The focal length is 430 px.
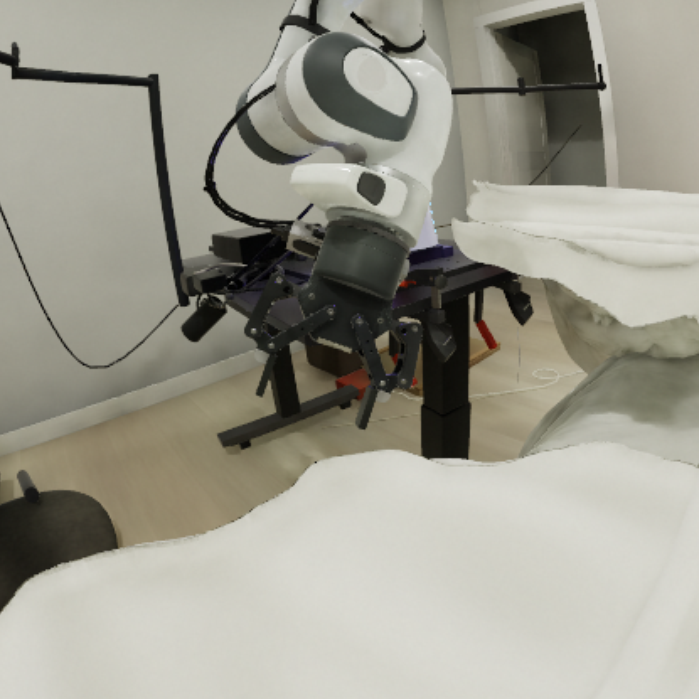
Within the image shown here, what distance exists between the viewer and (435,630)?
0.150 metres

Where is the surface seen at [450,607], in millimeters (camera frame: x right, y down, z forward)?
(43, 114, 162)

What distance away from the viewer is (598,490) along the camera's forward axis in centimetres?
20.9

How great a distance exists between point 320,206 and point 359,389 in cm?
153.4

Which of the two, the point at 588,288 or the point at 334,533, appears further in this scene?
the point at 588,288

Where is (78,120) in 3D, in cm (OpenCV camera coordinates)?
(-120.2, -95.2, 141.3)

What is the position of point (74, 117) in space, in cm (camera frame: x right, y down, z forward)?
(-121.5, -96.4, 139.8)

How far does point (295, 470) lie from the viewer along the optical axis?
1.463 metres

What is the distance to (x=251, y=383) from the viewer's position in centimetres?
214.8

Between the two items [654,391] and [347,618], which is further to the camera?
[654,391]

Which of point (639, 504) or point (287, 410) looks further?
point (287, 410)

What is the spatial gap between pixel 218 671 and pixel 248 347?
2197 millimetres

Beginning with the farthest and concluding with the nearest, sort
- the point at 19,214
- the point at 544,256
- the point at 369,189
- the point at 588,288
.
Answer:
the point at 19,214, the point at 544,256, the point at 588,288, the point at 369,189

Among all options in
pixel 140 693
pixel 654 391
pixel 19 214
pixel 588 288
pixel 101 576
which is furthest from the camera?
pixel 19 214

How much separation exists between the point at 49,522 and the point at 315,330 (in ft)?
4.129

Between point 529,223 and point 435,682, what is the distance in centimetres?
38.1

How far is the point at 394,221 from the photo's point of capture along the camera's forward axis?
33.6 centimetres

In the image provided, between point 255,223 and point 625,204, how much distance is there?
1.316 feet

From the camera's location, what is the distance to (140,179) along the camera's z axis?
5.524 ft

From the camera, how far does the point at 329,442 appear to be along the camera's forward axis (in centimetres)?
161.0

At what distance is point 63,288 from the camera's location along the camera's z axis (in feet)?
5.213

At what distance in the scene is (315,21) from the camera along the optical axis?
352mm

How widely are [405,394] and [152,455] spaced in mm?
1095
